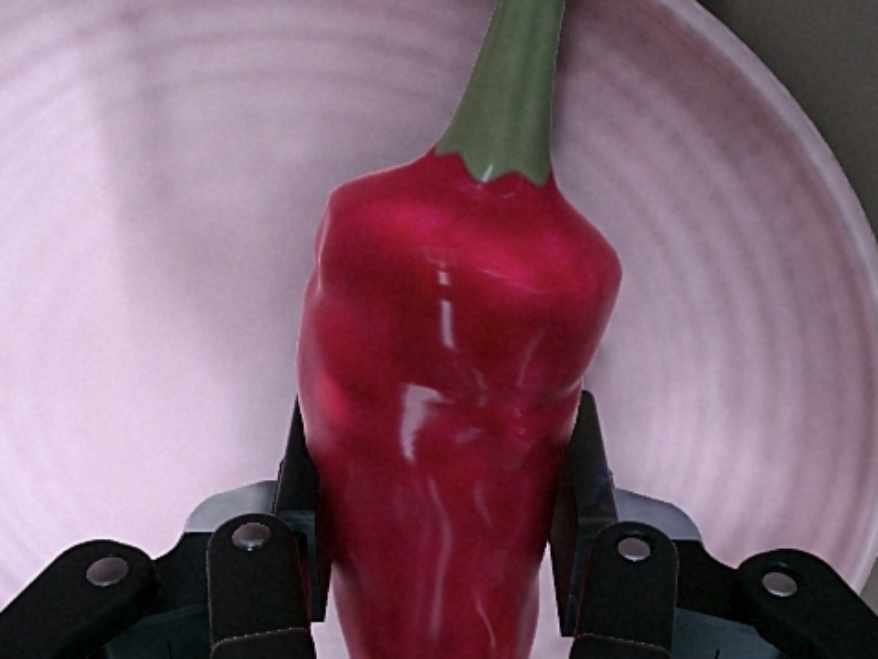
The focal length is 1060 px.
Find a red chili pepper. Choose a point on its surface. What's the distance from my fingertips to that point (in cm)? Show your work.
Where the fingertips would meet: pixel (438, 423), depth ≈ 18.7 cm
Red chili pepper: pixel (437, 383), depth ≈ 13.6 cm
Forward = object depth − fingertip depth = 13.6 − 18.7 = -5.1 cm
Right of the fingertips ≈ 0.1 cm
Down from the fingertips ≈ -0.9 cm
Straight-line distance = √(forward² + right² + down²) = √((-5.1)² + 0.1² + (-0.9)²) = 5.2 cm
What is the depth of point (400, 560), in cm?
15.6
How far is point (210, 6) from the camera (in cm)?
15.7
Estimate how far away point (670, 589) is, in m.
0.137
